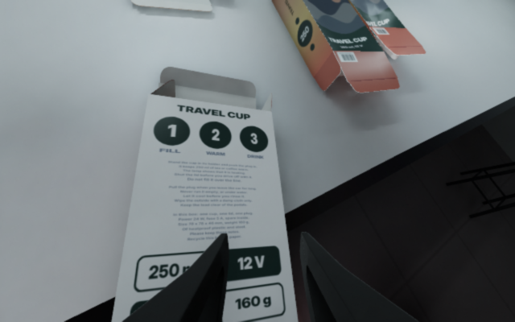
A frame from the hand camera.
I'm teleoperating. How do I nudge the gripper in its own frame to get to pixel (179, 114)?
72 millimeters to the left; 43 millimeters up; 104 millimeters forward.

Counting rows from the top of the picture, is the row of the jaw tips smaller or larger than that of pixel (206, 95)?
Larger.

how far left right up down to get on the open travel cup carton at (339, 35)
129 millimeters to the right; 132 millimeters up.

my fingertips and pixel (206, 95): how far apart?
Roughly 201 millimeters.

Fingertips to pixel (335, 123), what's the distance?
Roughly 267 millimeters.

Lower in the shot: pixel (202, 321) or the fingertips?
Pixel (202, 321).

